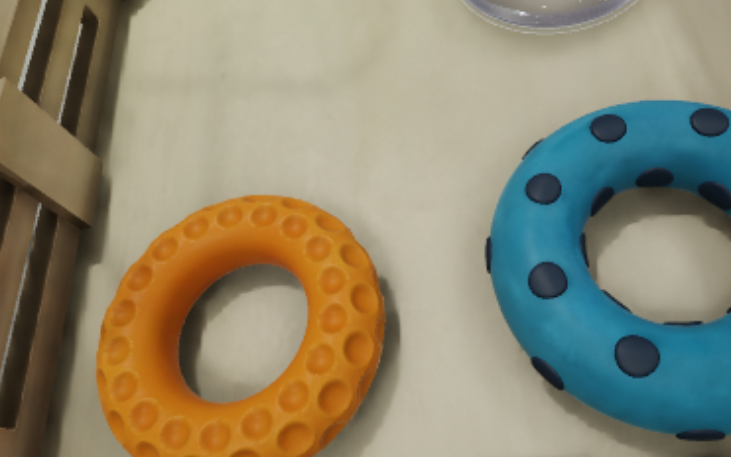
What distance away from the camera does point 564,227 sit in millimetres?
159

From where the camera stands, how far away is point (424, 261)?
0.628 feet

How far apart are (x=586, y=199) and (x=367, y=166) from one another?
0.262 feet

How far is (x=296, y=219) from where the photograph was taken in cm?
18.4

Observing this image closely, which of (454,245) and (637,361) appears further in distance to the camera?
(454,245)

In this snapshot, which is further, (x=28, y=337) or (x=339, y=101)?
(x=339, y=101)

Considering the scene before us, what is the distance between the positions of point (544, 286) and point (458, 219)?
5.1cm

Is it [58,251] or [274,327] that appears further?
[58,251]

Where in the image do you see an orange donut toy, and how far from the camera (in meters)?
(144,383), 0.172 meters

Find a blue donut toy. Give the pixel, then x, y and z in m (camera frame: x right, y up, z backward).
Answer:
(655,373), at (0.067, -0.034, -0.135)

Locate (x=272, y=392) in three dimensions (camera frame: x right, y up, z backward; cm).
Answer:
(-2.4, -4.3, -16.1)

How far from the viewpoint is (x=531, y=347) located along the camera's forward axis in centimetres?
15.3

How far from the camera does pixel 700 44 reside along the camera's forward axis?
0.664 feet

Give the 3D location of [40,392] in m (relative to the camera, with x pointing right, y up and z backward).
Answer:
(-0.103, -0.052, -0.199)

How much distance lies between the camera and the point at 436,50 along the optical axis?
230mm

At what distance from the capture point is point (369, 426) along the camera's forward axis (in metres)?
0.17

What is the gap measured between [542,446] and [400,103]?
0.13 meters

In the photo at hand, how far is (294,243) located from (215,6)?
0.15m

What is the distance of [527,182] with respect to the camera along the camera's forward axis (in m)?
0.17
